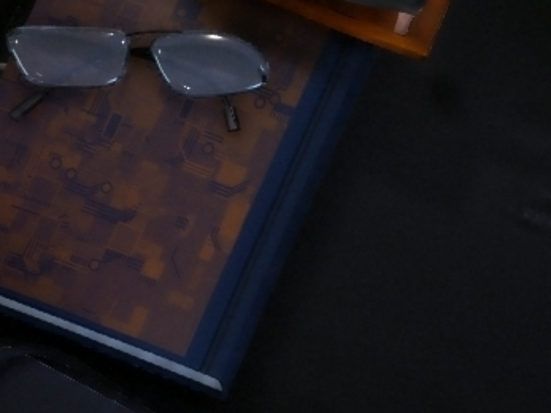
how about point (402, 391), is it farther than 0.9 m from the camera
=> yes
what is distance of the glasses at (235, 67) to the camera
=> Somewhere near 2.21 m.
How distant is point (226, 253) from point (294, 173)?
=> Just about 0.05 m.
